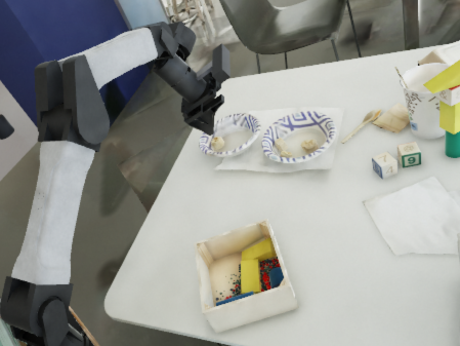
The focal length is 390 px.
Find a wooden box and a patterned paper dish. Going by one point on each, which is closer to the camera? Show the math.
Wooden box: at (223, 247), depth ~ 67.0 cm
Patterned paper dish: at (293, 126), depth ~ 85.9 cm
Comparison: 67.0 < 85.9
Closer to the camera: wooden box
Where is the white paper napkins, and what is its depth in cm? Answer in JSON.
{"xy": [421, 223], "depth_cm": 59.7}
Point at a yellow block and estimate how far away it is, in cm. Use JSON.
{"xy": [449, 116], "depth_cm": 61.3}
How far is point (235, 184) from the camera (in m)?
0.82
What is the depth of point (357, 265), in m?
0.59
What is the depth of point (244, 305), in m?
0.56
